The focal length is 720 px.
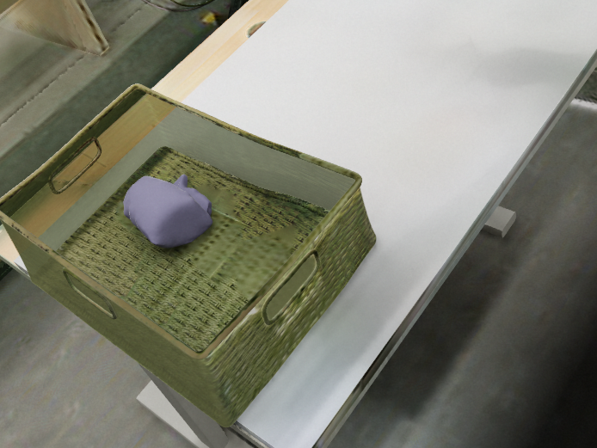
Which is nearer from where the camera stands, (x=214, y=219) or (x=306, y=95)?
(x=214, y=219)

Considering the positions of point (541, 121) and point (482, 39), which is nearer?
point (541, 121)

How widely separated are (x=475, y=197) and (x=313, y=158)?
205mm

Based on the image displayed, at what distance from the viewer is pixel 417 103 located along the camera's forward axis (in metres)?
0.967

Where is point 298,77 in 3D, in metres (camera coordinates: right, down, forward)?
(0.001, -0.218, 1.064)

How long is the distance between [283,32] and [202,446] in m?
0.773

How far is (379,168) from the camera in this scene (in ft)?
2.980

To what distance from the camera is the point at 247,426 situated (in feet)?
2.392

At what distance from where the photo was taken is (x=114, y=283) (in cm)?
88.8

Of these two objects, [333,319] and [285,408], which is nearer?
[285,408]

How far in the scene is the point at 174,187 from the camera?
894 mm

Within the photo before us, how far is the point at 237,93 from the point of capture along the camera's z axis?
1075mm

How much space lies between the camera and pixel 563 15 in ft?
3.303

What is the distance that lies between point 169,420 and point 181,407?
0.743ft

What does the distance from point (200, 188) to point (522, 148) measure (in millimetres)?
412

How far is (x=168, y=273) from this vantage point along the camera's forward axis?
2.877 ft

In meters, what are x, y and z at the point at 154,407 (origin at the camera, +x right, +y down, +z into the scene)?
(-0.287, 0.363, 1.441)
